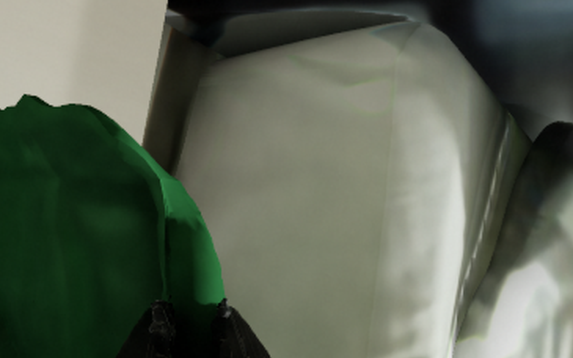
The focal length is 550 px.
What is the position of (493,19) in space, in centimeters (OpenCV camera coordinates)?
(13.7, -10.8, 38.2)

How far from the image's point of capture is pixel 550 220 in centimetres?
43.4

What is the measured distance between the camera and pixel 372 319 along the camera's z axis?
34.5 cm

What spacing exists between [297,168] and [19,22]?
207mm

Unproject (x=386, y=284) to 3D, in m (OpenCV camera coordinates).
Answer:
(0.058, 0.062, 0.347)

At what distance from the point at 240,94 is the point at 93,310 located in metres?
0.347

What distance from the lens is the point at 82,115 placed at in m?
0.096

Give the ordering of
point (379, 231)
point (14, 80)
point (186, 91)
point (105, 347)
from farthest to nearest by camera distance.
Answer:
point (186, 91) > point (379, 231) > point (14, 80) > point (105, 347)

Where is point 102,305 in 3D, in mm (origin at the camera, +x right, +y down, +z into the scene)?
(-39, 26, 113)

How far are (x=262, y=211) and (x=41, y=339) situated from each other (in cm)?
27.6

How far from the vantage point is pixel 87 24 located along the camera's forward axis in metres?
0.328

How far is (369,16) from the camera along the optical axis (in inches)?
15.58

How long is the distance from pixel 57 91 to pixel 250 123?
16.3cm

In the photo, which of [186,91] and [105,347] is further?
[186,91]

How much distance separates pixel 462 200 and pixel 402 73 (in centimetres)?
9.5

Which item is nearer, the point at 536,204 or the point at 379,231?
the point at 379,231

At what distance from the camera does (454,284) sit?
376 mm

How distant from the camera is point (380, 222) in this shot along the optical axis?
1.161 ft

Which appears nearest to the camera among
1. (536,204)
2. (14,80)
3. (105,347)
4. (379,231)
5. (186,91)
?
(105,347)

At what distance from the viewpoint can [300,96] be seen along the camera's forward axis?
40.5 centimetres

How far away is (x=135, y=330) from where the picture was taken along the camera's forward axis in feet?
0.267
